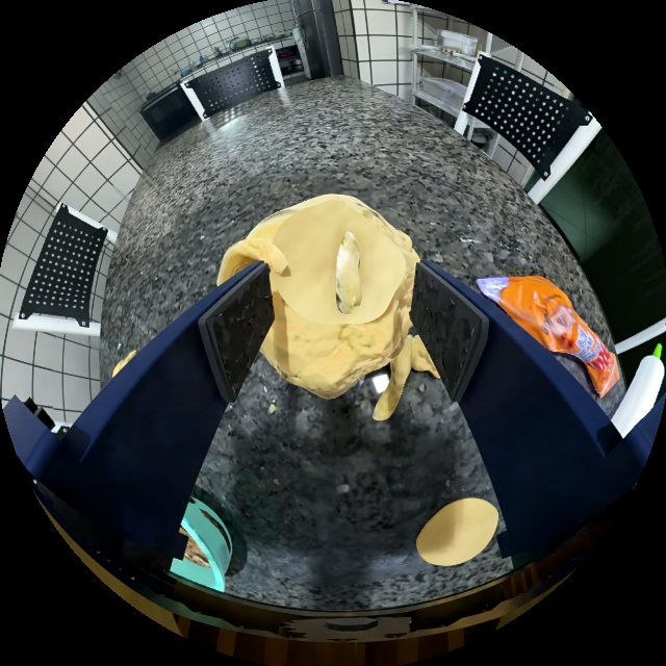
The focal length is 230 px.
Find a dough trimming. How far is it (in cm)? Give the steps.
Location: (396, 379)
Edge pixels: (381, 420), (410, 335)
Apparent size = √((410 − 381)² + (420 − 335)²) = 90 px
Real size ≈ 6.7 cm
Depth = focal length × real size ÷ apparent size = 230 × 6.7 ÷ 90 = 17.1 cm
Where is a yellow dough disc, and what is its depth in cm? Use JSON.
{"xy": [461, 538], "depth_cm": 12.1}
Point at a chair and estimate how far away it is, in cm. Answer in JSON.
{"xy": [536, 191], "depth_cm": 26.6}
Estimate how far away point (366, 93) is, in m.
0.333
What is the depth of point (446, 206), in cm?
21.0
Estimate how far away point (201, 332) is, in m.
0.045
